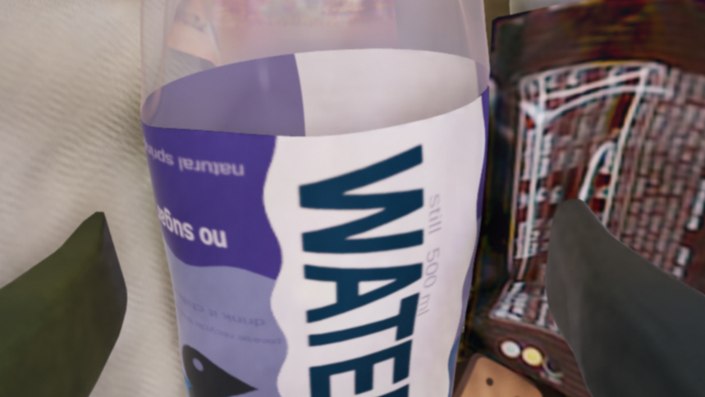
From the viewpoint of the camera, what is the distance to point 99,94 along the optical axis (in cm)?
14.3

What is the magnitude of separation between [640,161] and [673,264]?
26 mm

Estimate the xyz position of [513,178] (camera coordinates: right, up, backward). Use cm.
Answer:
(3.4, 0.4, -13.0)

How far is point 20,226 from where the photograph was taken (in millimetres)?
119

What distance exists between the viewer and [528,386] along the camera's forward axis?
17.5cm

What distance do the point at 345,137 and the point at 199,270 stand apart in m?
0.040

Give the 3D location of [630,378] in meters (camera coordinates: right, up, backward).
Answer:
(0.037, -0.024, -0.081)

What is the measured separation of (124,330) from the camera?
14.9 cm

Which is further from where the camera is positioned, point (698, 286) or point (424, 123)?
point (698, 286)

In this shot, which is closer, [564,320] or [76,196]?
[564,320]

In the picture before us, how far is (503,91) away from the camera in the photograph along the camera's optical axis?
119 millimetres

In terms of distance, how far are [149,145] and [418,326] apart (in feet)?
0.220

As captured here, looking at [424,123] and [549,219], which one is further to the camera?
[549,219]

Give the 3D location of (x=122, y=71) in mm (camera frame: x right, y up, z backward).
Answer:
(-57, 32, -152)

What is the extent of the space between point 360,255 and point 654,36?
0.067 metres

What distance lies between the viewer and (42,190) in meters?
0.125

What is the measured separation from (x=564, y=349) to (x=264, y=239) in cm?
8.8

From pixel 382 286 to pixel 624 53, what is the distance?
6.4 centimetres

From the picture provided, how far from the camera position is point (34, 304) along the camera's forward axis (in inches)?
3.28

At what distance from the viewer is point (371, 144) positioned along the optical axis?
0.342 ft

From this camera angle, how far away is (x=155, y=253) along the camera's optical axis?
16.3cm
